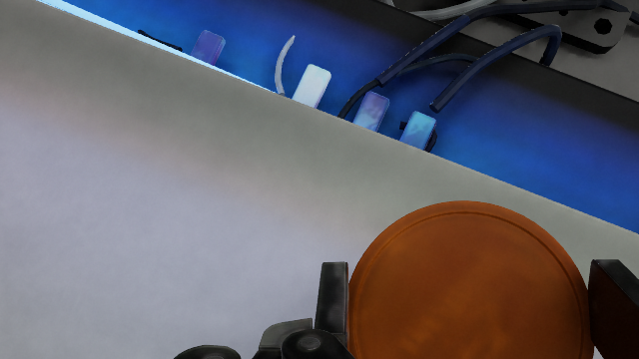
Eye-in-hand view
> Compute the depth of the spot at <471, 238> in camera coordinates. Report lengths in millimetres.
164 mm
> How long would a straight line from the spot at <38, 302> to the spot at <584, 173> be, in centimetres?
24.5 cm
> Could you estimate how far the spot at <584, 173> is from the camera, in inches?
11.0 in
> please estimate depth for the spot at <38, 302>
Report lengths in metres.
0.244 m
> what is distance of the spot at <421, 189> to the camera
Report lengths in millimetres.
237 mm
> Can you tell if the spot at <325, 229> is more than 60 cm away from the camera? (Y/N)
N
